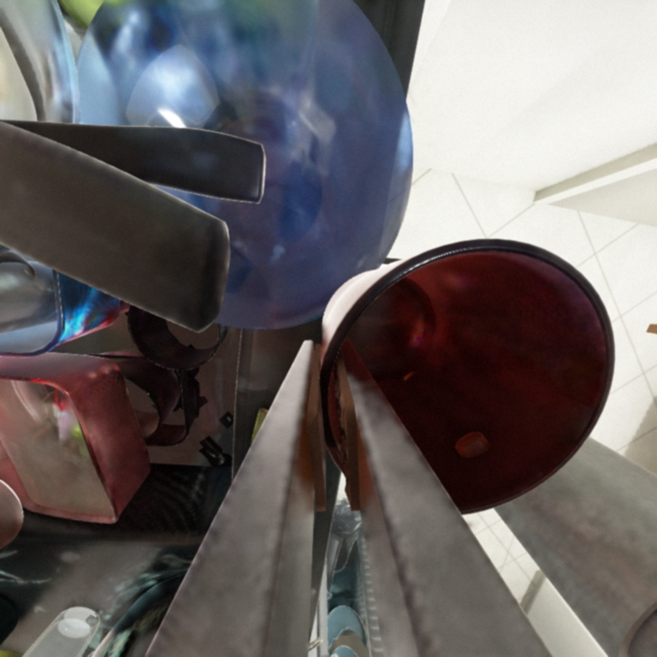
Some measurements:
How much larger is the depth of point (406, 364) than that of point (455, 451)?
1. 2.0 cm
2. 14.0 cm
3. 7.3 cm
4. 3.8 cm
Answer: 3. 7.3 cm
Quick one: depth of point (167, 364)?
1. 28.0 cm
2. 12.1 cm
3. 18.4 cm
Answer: 1. 28.0 cm
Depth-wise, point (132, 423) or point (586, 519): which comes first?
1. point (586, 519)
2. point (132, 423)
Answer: 1. point (586, 519)
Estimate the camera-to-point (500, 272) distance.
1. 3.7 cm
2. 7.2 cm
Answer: 2. 7.2 cm
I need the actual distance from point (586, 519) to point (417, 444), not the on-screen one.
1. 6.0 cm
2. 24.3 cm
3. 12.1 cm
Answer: 2. 24.3 cm
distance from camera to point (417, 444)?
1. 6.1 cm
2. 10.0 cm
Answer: 2. 10.0 cm
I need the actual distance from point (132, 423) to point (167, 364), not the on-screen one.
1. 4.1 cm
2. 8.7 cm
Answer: 2. 8.7 cm
